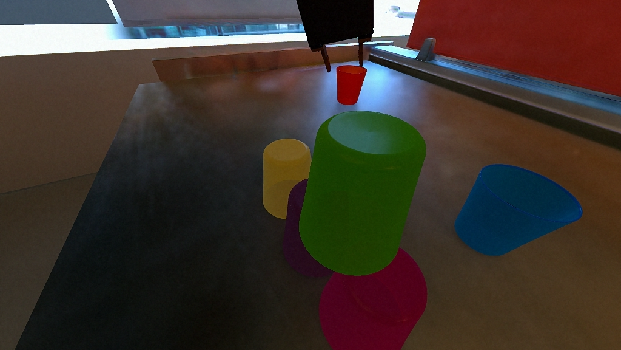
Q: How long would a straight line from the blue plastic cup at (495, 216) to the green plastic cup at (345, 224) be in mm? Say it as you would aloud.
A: One hundred eighty-six millimetres.
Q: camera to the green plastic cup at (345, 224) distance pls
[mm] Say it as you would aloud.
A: One hundred nine millimetres.
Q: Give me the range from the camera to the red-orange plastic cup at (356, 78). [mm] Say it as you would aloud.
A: Four hundred ninety-seven millimetres.
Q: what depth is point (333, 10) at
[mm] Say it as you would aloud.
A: Three hundred eighty-nine millimetres.
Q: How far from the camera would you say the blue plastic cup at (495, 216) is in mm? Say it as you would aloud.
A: One hundred ninety-eight millimetres.
